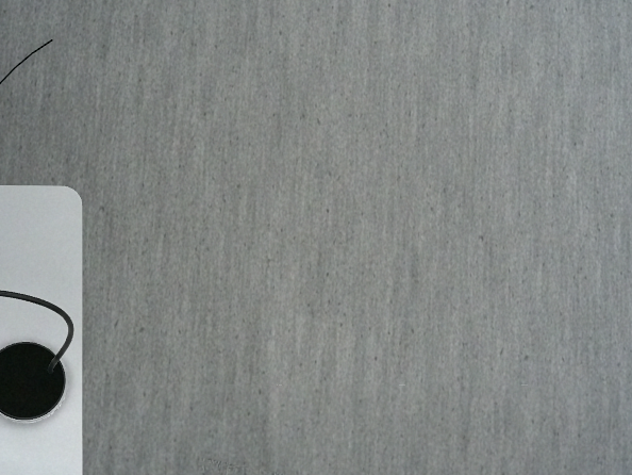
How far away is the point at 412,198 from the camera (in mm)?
5623

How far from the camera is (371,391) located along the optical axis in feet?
17.86

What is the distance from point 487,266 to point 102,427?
1.09 meters

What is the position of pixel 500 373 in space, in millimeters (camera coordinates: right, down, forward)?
(478, 351, 5493)

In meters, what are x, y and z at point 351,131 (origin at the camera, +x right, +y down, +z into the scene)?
(0.095, -0.283, 5.666)

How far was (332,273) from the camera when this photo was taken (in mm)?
5534

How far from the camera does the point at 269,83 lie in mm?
5686

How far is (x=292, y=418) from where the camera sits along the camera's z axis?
5.40m

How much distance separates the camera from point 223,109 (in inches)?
222.42

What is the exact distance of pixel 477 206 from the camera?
18.486ft

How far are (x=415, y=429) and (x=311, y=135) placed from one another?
0.84 metres

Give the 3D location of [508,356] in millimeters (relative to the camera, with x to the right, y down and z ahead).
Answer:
(499, 308, 5510)

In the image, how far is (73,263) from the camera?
4.70 m

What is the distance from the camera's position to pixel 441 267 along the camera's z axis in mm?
5569

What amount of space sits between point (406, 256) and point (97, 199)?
0.82m

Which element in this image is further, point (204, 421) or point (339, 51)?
point (339, 51)

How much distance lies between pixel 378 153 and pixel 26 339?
4.496 ft

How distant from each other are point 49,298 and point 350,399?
1.06 meters

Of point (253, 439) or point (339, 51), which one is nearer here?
point (253, 439)

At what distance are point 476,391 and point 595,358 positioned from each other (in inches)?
13.06
